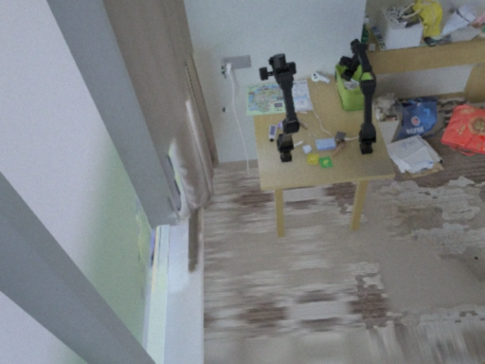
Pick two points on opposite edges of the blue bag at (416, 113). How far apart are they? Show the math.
Real size: about 30.4 cm
Edge pixels: (415, 135), (417, 97)
Size in pixels = sqrt((417 - 415)^2 + (135 - 97)^2) = 38 px
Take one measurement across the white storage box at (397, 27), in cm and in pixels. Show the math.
Real size: about 29.1 cm
Edge pixels: (380, 27), (423, 27)
Size in pixels = 423 - 380 = 43 px
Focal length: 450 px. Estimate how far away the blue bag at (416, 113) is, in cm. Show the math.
Distance from the camera = focal length * real size / size in pixels = 450 * 30.4 / 38 = 360.0 cm
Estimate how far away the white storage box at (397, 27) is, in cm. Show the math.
Distance from the camera = focal length * real size / size in pixels = 450 * 29.1 / 43 = 304.5 cm
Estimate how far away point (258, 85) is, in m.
3.015
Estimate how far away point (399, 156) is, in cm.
342.5
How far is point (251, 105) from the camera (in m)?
2.900
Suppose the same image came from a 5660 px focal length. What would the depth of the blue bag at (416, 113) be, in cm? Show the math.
Distance from the camera = focal length * real size / size in pixels = 5660 * 30.4 / 38 = 4528.0 cm
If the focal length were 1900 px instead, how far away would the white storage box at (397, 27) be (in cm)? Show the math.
Distance from the camera = focal length * real size / size in pixels = 1900 * 29.1 / 43 = 1285.8 cm
